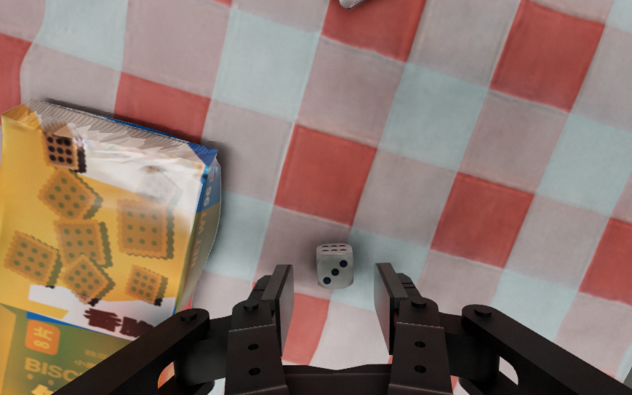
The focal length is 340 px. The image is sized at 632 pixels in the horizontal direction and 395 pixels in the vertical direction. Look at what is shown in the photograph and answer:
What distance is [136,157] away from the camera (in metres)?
0.14

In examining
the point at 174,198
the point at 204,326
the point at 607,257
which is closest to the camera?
the point at 204,326

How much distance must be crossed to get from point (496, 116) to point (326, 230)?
0.319 feet

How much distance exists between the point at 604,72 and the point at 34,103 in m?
0.25

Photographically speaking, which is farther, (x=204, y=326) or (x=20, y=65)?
(x=20, y=65)

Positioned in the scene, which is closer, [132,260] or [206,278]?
[132,260]

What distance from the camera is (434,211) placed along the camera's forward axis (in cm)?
16.8

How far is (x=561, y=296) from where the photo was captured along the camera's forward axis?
0.17 meters

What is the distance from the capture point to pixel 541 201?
6.45 inches

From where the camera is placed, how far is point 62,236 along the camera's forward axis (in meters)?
0.15

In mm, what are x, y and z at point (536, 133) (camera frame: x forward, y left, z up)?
(158, -104, 30)

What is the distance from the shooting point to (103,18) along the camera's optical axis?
153 millimetres

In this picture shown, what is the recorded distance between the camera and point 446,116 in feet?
0.52

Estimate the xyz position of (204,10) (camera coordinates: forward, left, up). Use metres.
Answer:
(0.151, 0.049, 0.082)

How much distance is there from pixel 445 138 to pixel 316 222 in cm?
7.5

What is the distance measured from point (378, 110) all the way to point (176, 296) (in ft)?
0.41

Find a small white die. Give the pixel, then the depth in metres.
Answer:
(336, 266), 0.155 metres

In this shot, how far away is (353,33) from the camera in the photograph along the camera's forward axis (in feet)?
0.50
